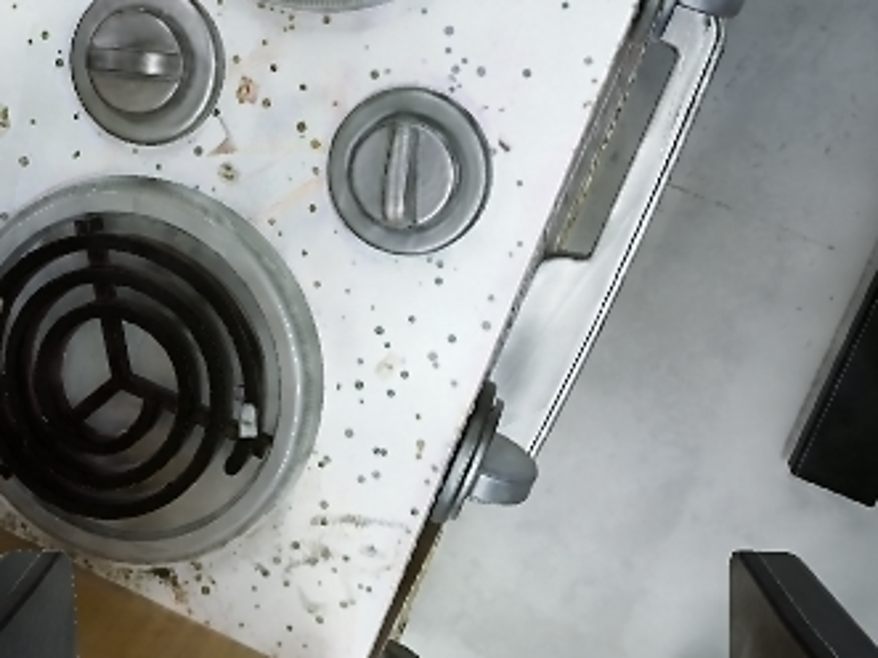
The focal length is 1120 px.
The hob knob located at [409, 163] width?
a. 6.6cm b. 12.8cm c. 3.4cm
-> c
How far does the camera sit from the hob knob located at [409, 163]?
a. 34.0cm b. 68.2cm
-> a
